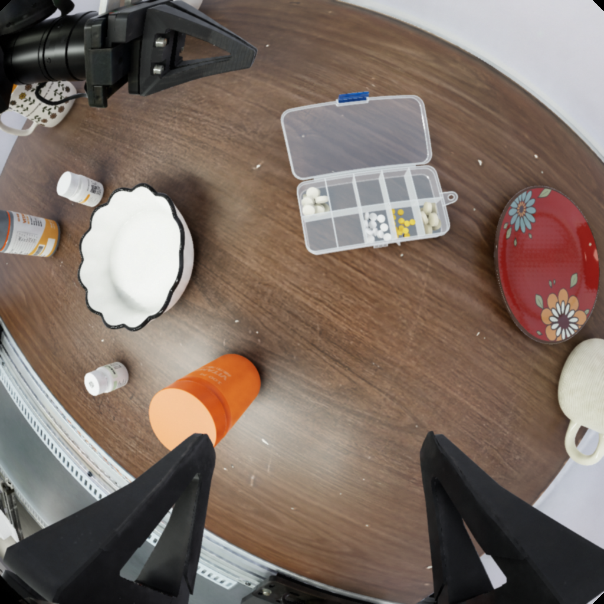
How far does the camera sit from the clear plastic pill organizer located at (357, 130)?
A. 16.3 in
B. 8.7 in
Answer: B
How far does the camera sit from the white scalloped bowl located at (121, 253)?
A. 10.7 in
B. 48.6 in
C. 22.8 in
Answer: A
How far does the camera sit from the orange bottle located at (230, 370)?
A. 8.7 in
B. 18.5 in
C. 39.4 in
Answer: A
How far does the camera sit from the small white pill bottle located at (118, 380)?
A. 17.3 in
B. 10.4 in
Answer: B
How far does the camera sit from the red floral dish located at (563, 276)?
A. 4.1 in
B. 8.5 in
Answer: B
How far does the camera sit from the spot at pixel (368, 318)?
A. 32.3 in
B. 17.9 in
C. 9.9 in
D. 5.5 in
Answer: C
